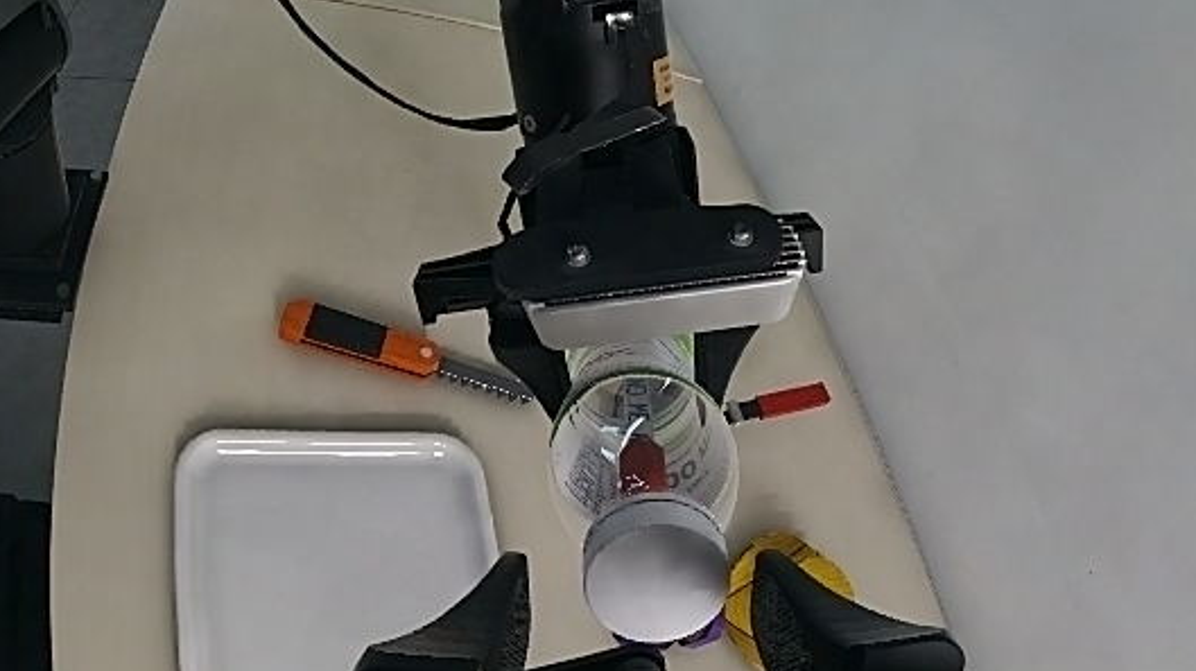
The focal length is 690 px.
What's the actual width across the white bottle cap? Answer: Approx. 3.8cm
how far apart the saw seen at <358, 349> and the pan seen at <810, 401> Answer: Approx. 36.1cm
